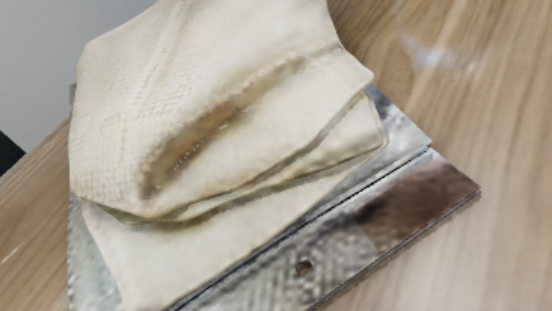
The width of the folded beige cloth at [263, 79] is thirteen centimetres.
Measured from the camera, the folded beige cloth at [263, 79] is eighteen centimetres away.
